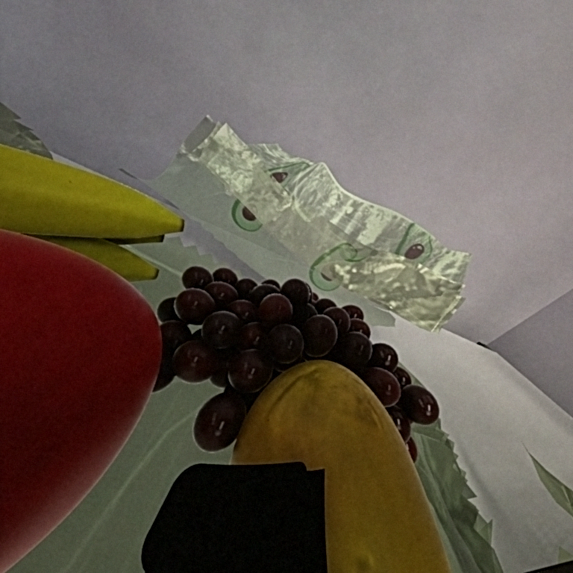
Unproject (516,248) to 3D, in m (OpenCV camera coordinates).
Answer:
(0.451, -0.074, 0.381)

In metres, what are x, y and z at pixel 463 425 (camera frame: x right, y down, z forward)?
(0.173, 0.136, 0.190)

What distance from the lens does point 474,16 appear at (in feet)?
0.686

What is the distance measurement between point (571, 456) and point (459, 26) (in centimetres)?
53.4

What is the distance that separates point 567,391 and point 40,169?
2.732 ft

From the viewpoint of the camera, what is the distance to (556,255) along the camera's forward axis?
39.9cm

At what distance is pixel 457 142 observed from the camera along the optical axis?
0.893 feet

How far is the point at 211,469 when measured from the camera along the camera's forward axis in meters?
0.013

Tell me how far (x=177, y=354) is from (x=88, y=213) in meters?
0.079

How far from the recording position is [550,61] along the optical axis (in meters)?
0.234

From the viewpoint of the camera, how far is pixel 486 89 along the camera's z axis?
0.799 feet

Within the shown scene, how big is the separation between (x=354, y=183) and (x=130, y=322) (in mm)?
324

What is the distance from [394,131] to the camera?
10.22 inches

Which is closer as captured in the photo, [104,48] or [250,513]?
[250,513]

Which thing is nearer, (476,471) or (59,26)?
(476,471)

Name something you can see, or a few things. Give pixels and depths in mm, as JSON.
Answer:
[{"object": "pale green plastic bag", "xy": [202, 186], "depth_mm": 204}]

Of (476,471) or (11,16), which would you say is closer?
(476,471)

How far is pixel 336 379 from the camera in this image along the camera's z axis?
0.235 ft
